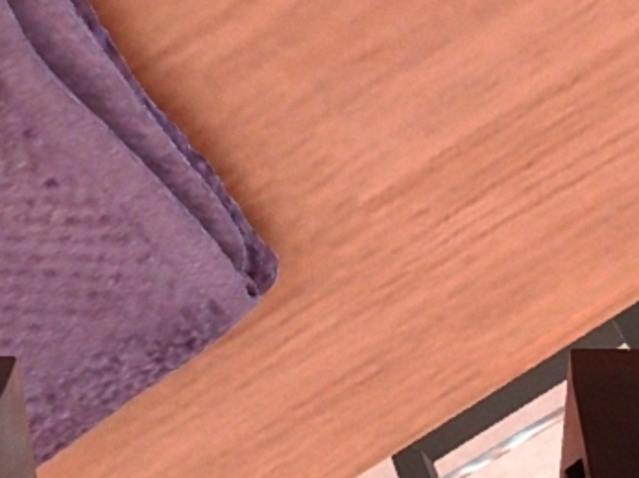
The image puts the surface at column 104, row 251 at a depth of 20.9 cm.
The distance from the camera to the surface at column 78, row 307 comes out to 21.4 cm.
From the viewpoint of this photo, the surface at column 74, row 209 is 20.4 cm away.
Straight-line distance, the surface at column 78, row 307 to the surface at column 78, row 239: 1.3 cm.
